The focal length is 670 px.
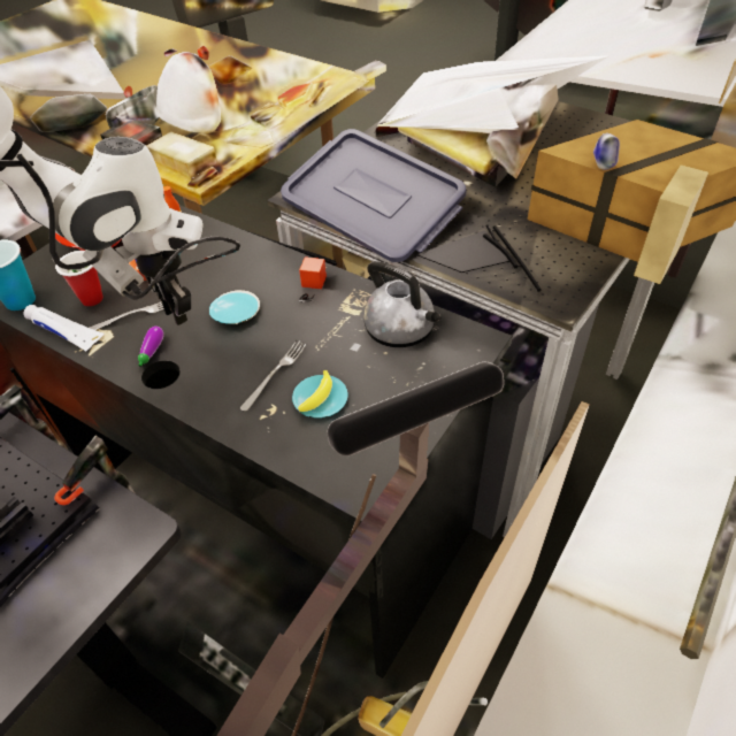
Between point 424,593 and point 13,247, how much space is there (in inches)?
47.46

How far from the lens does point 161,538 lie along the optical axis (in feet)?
3.369

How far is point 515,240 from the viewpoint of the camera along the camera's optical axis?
1.367m

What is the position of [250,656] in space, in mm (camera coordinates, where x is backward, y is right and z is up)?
(-1635, -289, -707)

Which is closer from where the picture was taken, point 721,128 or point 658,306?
point 721,128

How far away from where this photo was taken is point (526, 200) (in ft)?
4.794

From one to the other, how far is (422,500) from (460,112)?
814 mm

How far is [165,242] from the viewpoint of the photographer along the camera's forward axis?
1084mm

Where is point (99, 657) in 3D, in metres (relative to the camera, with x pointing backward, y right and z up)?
(-1.461, -0.589, -0.634)

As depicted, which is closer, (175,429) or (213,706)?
(175,429)

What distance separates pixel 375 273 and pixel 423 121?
0.404 metres

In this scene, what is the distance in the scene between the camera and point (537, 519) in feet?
2.196

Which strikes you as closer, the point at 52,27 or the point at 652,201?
the point at 652,201

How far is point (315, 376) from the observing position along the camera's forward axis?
48.74 inches

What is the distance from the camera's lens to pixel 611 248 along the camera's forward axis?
1327 millimetres

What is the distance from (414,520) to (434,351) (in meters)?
0.323

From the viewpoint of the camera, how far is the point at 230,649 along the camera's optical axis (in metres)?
1.648
